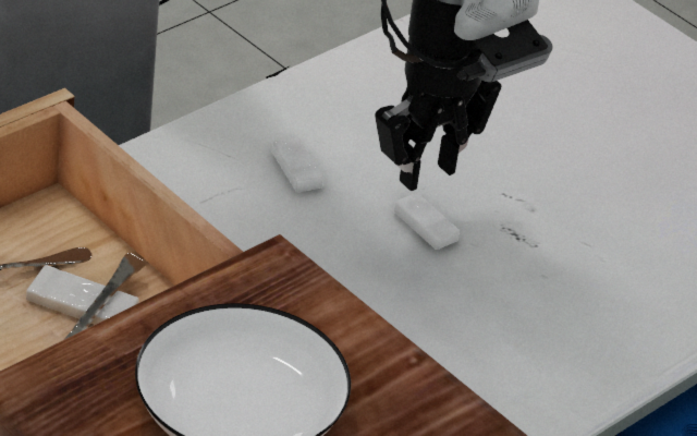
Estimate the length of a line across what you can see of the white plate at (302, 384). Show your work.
True size ≈ 17.7 cm
Opposite edges: (135, 369), (348, 369)
Apparent size = 348 − 135 = 213 px
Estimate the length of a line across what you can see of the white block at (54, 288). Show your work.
True size ≈ 6.0 cm
Opposite edges: (33, 281), (92, 302)
Apparent size = √((92 − 33)² + (302 − 281)²) = 63 px
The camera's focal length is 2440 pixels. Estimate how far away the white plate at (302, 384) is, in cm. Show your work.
Distance = focal length × true size ÷ apparent size = 2440 × 17.7 ÷ 213 = 202.8 cm
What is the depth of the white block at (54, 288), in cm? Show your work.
Distance = focal length × true size ÷ apparent size = 2440 × 6.0 ÷ 63 = 232.4 cm
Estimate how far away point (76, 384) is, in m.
2.02
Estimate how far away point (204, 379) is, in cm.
203.7
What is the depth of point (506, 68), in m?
2.23
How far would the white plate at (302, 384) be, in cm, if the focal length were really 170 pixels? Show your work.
Distance = focal length × true size ÷ apparent size = 170 × 17.7 ÷ 213 = 14.1 cm
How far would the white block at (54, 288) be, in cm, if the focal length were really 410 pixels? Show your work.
Distance = focal length × true size ÷ apparent size = 410 × 6.0 ÷ 63 = 39.0 cm
